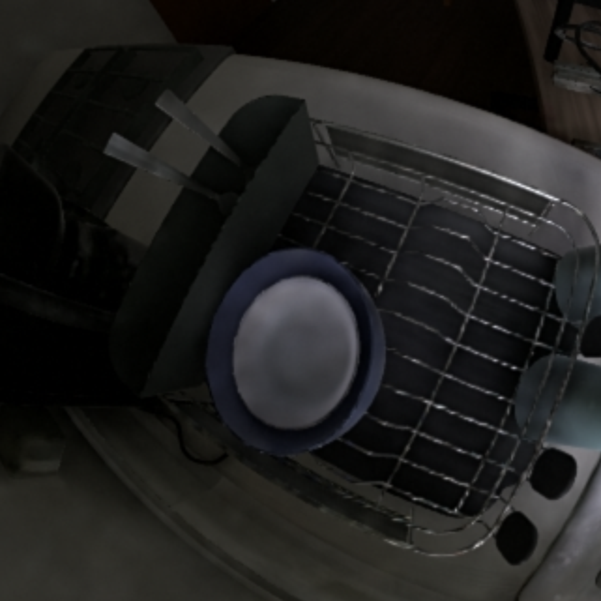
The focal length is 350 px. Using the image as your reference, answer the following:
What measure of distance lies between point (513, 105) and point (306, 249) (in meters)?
1.53

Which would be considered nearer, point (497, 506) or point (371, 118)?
point (497, 506)

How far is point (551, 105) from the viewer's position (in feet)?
1.41

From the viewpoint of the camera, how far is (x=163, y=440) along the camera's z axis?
16.72 inches

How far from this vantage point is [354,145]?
33.3cm

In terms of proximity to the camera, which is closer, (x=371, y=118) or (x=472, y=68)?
(x=371, y=118)

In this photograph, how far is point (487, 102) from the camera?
4.301 ft

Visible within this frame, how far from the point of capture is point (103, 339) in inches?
12.38

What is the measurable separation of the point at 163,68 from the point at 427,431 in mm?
851

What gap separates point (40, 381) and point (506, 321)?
460 mm

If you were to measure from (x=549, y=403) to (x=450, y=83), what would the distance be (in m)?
1.75

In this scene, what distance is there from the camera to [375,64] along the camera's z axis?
1556mm

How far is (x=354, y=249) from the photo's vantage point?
382mm

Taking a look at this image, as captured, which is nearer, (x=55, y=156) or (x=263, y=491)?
(x=263, y=491)

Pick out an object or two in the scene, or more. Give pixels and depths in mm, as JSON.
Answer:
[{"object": "blue bowl", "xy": [274, 347], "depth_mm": 345}, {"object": "dish rack cutlery holder", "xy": [169, 339], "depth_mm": 281}]

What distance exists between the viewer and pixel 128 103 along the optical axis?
63.5 cm

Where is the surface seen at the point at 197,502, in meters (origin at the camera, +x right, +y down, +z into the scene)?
(-0.122, 0.230, 0.341)

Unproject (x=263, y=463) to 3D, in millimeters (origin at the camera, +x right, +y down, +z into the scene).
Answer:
(-36, 145, 288)
